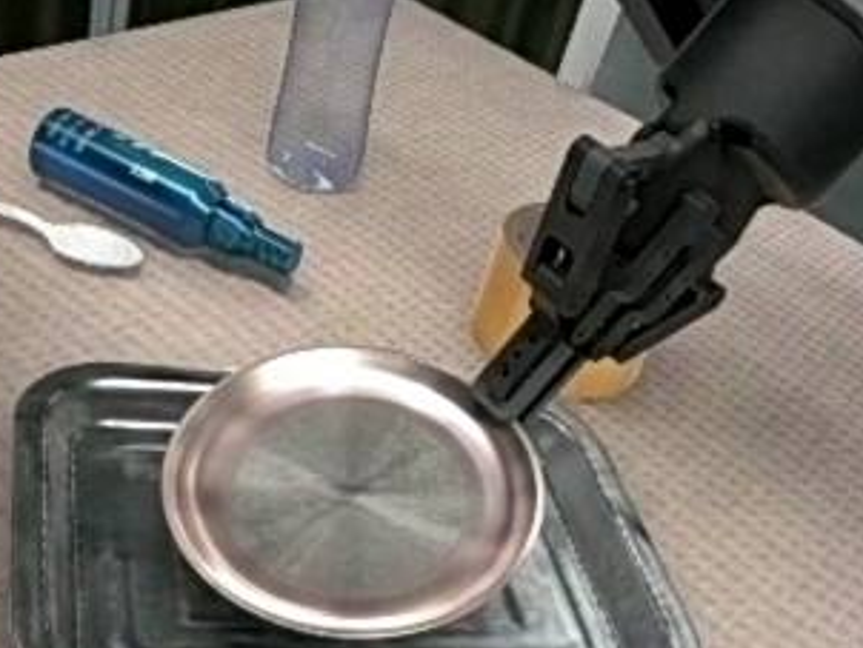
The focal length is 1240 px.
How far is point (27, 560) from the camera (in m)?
0.443
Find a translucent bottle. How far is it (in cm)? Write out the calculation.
Pixel: (338, 78)
Edges: (288, 42), (379, 62)
Size in the image = sqrt((379 - 288)**2 + (62 - 42)**2) = 93 px
Actual size ~ 5.1 cm
Depth = focal length * actual size / size in the image = 1240 * 5.1 / 93 = 68.0 cm
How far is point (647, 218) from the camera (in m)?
0.436
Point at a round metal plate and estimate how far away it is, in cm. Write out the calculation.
Pixel: (324, 438)
Edges: (160, 492), (545, 492)
Size in the image = 545 - 160 = 385 px
Actual size ~ 14.2 cm
Depth = focal length * actual size / size in the image = 1240 * 14.2 / 385 = 45.7 cm
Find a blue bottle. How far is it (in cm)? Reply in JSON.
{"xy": [81, 141], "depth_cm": 63.5}
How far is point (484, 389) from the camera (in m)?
0.479
